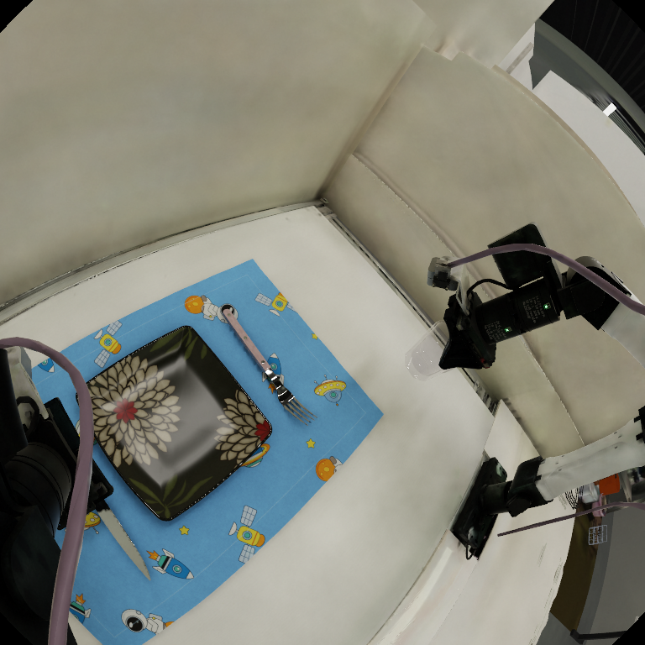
Question: distance camera the spot at column 331, row 534
Use a full sentence.
Answer: Along the camera's viewing axis, the spot at column 331, row 534 is 34 centimeters out.

Question: How far into the scene is the fork located at column 236, row 327, counting from the camera? Use a full sentence.
Answer: The distance from the camera to the fork located at column 236, row 327 is 44 centimeters.

Question: Estimate how far from the lens the spot at column 66, row 469 is. Use a full sentence.
Answer: The spot at column 66, row 469 has a depth from the camera of 15 centimeters.

Question: I'd like to know the distance between the dark floral plate located at column 187, row 402 and the spot at column 242, row 474. Use a full sentence.
Answer: Taking depth into account, the dark floral plate located at column 187, row 402 and the spot at column 242, row 474 are 12 centimeters apart.

Question: How far away does the dark floral plate located at column 187, row 402 sit from the point where this was shot? Use a full sentence.
Answer: From the viewpoint of this photo, the dark floral plate located at column 187, row 402 is 35 centimeters away.

Question: Could you estimate how far the knife located at column 108, row 517 is from the camera? Use a full sentence.
Answer: In this image, the depth of the knife located at column 108, row 517 is roughly 23 centimeters.

